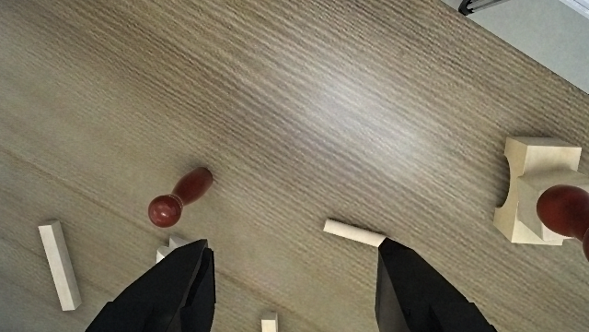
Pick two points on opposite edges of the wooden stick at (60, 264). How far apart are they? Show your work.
Actual span ≈ 7.1 cm
Endpoints: (48, 221), (73, 309)
Apparent span = √((73 − 48)² + (309 − 221)²) = 91 px
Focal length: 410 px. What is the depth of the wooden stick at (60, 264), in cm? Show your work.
Depth = focal length × actual span ÷ apparent span = 410 × 7.1 ÷ 91 = 32.0 cm
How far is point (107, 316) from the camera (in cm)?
8.8
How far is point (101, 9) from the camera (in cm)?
26.4
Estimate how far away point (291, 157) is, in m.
0.277
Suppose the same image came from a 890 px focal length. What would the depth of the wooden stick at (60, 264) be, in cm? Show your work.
Depth = focal length × actual span ÷ apparent span = 890 × 7.1 ÷ 91 = 69.4 cm
